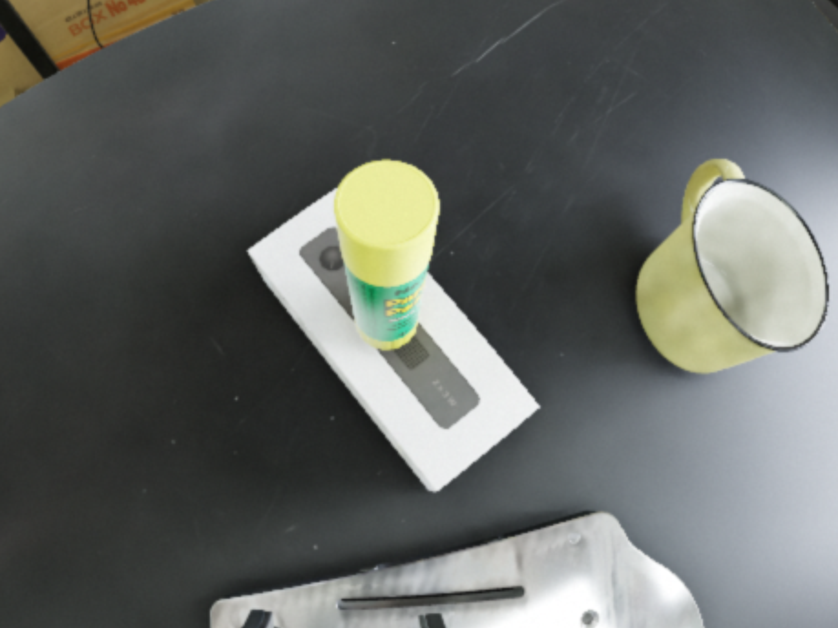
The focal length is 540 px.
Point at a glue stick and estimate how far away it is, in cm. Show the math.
Position in the image: (384, 329)
Edges: (352, 307), (419, 306)
Apparent size = sqrt((419 - 352)^2 + (307 - 306)^2) = 67 px
Real size ≈ 2.6 cm
Distance from the camera = focal length * real size / apparent size = 540 * 2.6 / 67 = 21.0 cm
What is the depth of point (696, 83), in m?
0.333
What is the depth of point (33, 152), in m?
0.337
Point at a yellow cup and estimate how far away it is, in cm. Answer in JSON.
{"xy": [760, 278], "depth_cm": 26.6}
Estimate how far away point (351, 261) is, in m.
0.162
